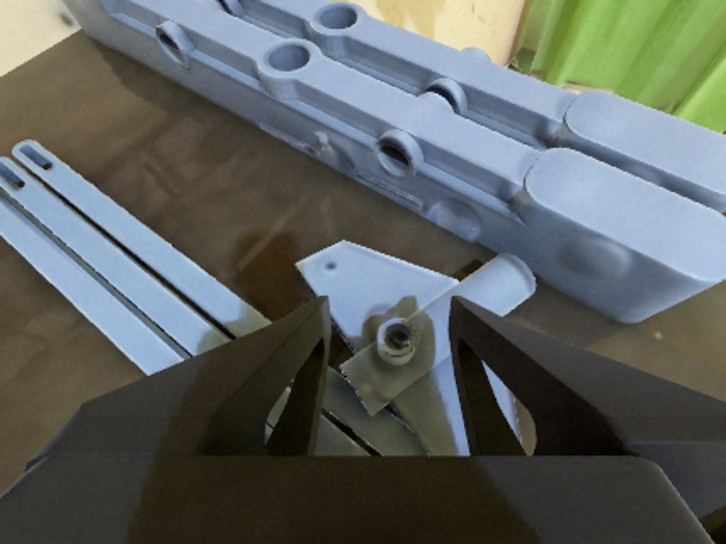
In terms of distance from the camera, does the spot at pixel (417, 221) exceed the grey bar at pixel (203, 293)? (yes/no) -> Yes
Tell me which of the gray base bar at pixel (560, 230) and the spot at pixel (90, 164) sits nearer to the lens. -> The gray base bar at pixel (560, 230)
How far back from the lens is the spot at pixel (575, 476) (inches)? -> 1.4 in
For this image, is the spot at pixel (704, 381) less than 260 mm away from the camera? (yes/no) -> Yes
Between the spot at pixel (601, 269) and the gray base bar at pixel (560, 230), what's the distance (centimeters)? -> 2.5 cm
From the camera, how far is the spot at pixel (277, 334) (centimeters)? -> 7.4 cm
